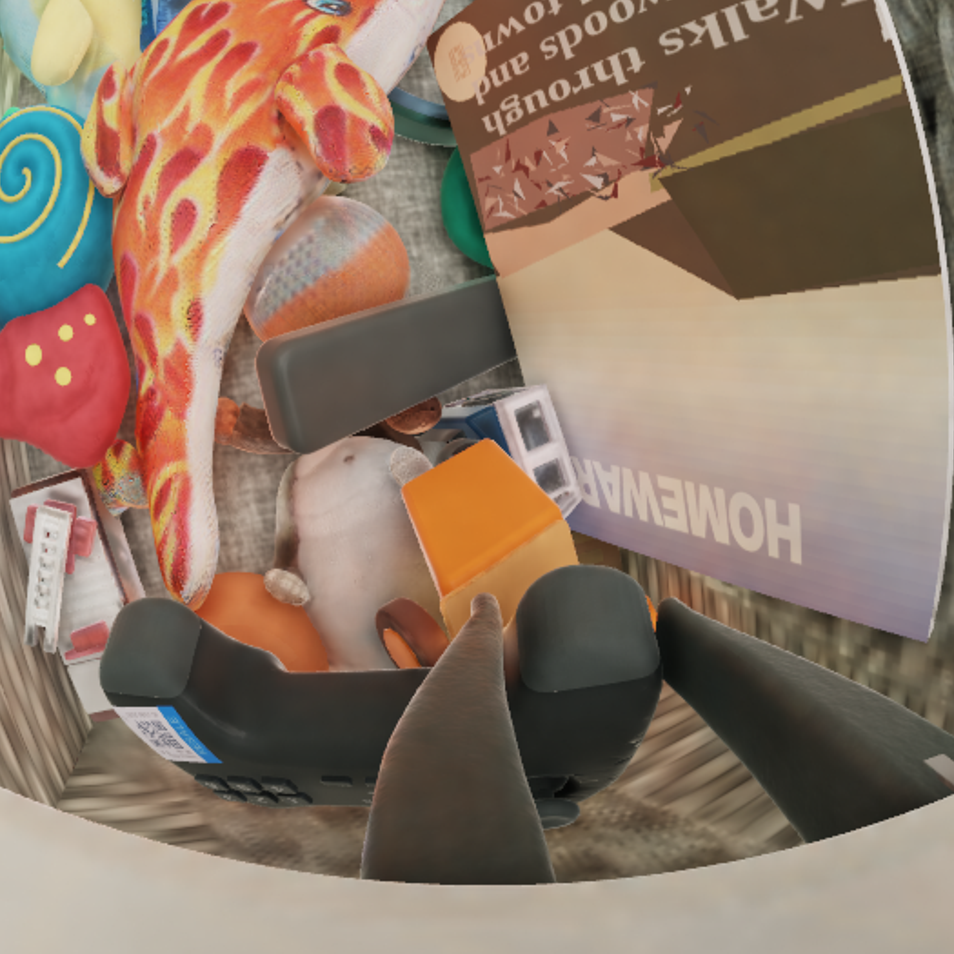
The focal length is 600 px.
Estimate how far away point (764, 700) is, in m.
0.087
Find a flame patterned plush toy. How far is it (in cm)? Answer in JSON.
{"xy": [218, 177], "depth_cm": 20.0}
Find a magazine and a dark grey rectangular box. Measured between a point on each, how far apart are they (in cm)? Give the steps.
Magazine: at (644, 124), depth ≈ 18.5 cm
Dark grey rectangular box: at (418, 351), depth ≈ 25.2 cm
Gap in the image plane ≈ 10.9 cm
Depth gap = 25.2 - 18.5 = 6.7 cm
Distance = sqrt(gap in the image plane^2 + depth gap^2) = sqrt(10.9^2 + 6.7^2) = 12.8 cm
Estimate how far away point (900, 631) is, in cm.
15.7
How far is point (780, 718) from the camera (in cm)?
8.1
